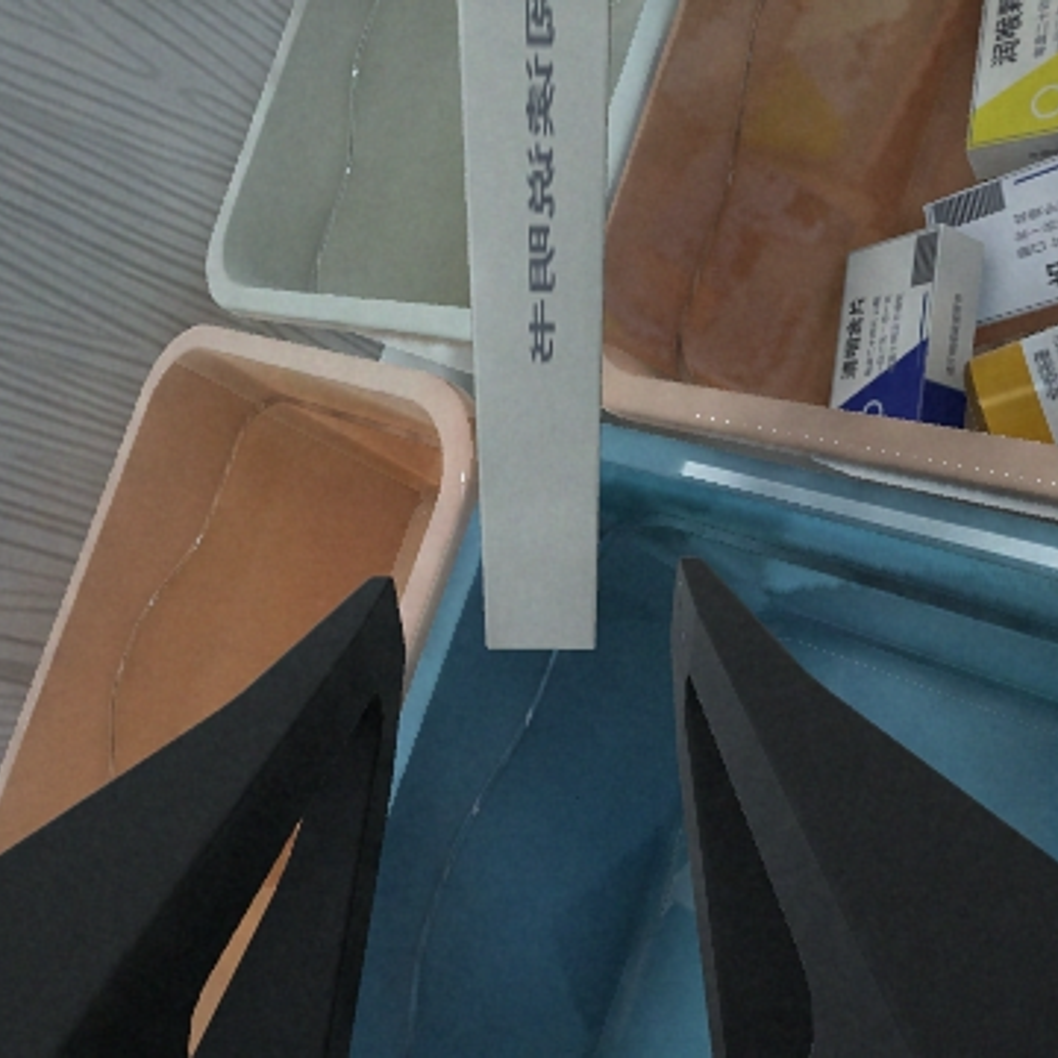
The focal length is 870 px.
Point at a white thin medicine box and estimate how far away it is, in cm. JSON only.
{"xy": [556, 263], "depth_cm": 11.0}
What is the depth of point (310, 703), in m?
0.079
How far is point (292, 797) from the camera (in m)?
0.075
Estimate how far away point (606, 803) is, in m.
0.346
